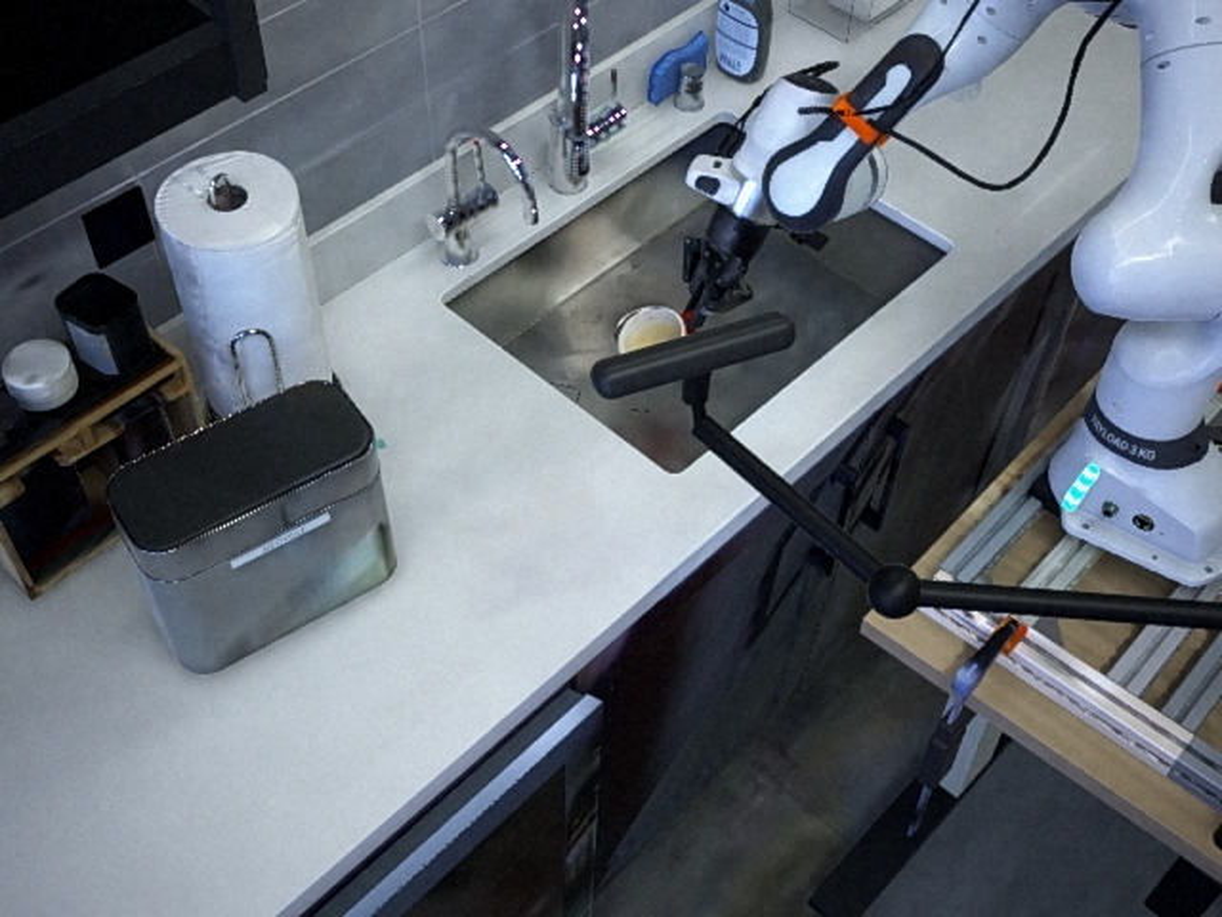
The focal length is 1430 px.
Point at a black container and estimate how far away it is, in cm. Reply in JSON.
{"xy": [107, 312], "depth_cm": 148.9}
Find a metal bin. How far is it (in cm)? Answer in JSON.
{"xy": [203, 530], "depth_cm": 132.1}
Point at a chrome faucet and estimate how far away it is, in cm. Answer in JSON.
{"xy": [443, 226], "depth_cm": 179.7}
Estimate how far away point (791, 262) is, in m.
2.123
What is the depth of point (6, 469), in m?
1.389
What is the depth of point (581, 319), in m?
2.044
